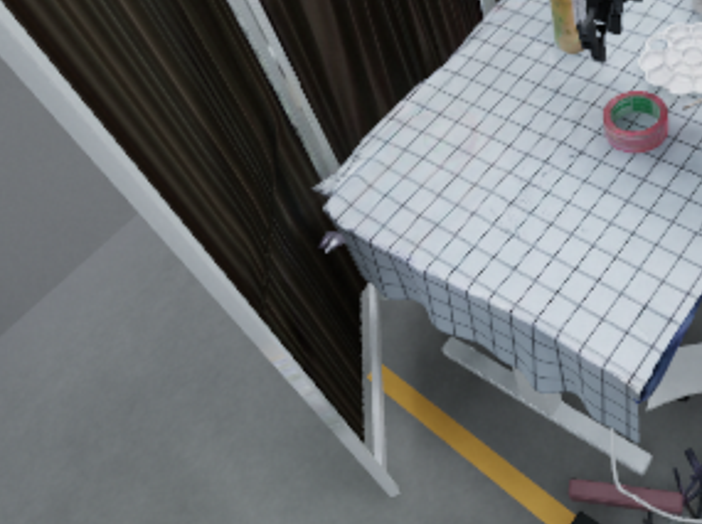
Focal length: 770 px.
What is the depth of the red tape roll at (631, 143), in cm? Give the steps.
Real size ~ 9.9 cm
Edge pixels: (604, 121), (667, 121)
Size in pixels = 667 - 604 = 63 px
Distance from the camera = focal length * real size / size in pixels = 770 * 9.9 / 63 = 121.0 cm
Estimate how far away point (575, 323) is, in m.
1.072
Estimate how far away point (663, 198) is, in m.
1.176
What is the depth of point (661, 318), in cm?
105.2
